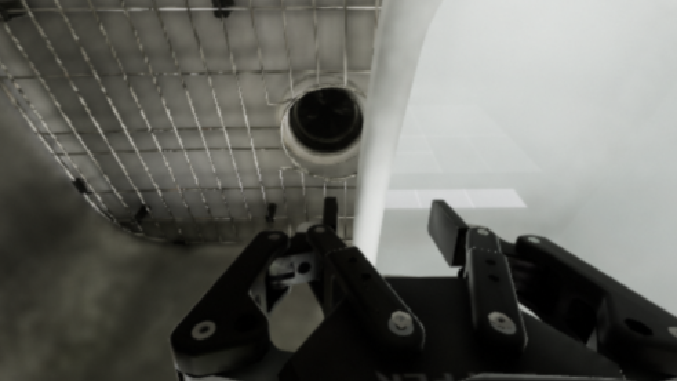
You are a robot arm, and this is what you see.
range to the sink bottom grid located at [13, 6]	25.1 centimeters
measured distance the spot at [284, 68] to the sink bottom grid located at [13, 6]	23.6 centimeters
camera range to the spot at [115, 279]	39.3 centimeters
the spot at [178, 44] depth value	28.7 centimeters
